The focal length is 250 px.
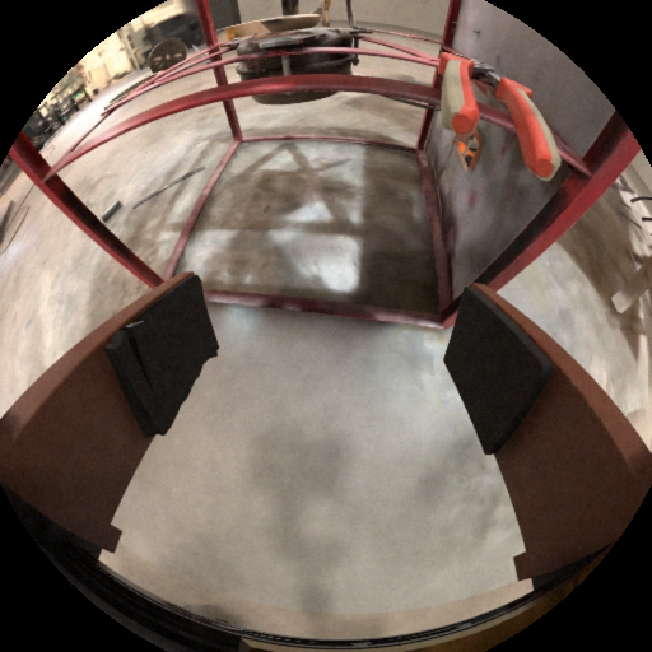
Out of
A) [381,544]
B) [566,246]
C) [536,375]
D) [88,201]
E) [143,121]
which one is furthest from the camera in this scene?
[88,201]

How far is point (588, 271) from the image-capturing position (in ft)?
1.569

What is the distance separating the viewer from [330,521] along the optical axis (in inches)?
13.08

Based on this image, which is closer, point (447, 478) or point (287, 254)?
point (447, 478)

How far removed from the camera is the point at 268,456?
36.9 centimetres

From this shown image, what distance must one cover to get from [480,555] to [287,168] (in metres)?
1.024

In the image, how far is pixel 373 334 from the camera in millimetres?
429

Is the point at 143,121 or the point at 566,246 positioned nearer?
the point at 143,121

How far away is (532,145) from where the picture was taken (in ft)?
0.188

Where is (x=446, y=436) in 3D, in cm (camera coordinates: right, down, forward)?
(21.0, 19.2, 37.2)

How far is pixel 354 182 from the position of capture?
0.543 m

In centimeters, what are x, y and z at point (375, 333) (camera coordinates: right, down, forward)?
(8.6, 1.2, 43.0)

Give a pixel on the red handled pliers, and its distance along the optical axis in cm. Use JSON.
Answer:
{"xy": [545, 153], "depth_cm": 5.4}

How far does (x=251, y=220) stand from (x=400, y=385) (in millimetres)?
459

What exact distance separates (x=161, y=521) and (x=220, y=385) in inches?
13.44

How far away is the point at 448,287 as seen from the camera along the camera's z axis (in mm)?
433

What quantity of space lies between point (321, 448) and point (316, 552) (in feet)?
0.680

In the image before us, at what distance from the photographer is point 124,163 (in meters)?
0.666
